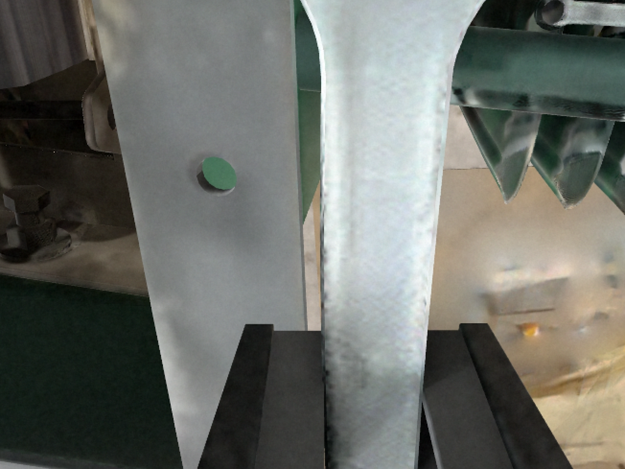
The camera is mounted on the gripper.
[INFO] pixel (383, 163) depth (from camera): 2.3 inches.
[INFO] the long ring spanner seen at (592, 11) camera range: 12.5 inches.
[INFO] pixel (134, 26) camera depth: 4.7 inches.
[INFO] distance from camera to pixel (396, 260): 2.5 inches.
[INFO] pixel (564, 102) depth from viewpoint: 13.0 inches.
